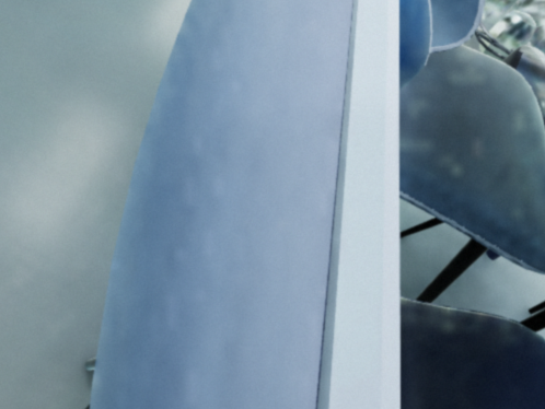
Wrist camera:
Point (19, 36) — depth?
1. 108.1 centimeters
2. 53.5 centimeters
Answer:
1
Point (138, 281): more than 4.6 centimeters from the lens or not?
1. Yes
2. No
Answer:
1
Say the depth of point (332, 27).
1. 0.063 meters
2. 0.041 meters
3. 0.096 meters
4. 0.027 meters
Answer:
1
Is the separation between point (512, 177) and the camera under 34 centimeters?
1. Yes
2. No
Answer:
2
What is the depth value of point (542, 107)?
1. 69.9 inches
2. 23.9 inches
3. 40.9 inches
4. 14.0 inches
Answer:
1
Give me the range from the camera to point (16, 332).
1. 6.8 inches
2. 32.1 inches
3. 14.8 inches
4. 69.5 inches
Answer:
2
